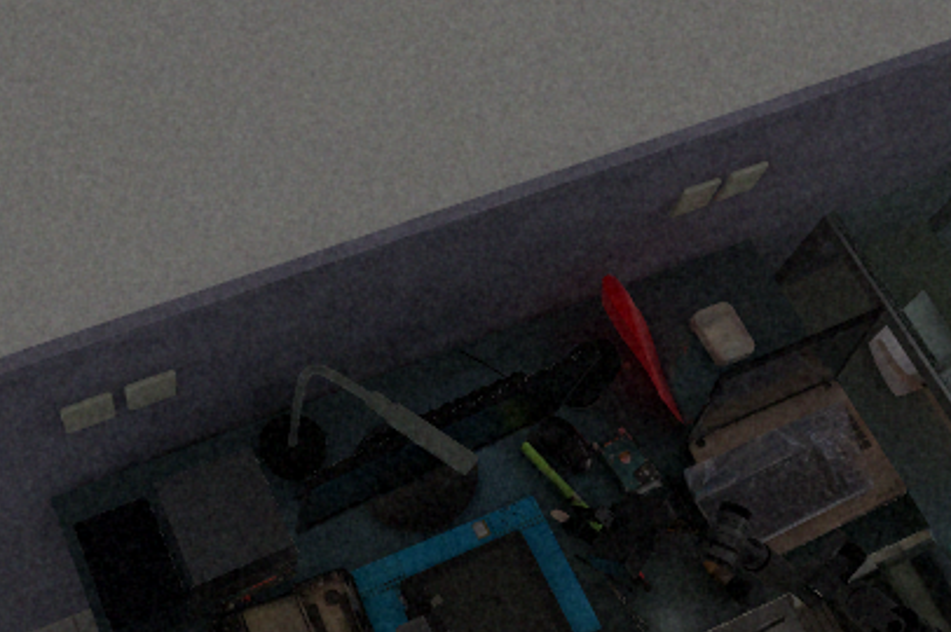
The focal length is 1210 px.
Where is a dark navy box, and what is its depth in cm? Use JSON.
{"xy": [132, 544], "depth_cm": 193.6}
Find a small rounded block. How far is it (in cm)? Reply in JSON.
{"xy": [727, 349], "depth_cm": 233.5}
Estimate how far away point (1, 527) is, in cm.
212.1
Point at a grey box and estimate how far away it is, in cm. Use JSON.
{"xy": [244, 530], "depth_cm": 194.7}
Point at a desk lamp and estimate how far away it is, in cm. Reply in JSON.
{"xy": [289, 438], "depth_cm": 212.7}
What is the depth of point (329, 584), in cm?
205.2
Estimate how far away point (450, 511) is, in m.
2.148
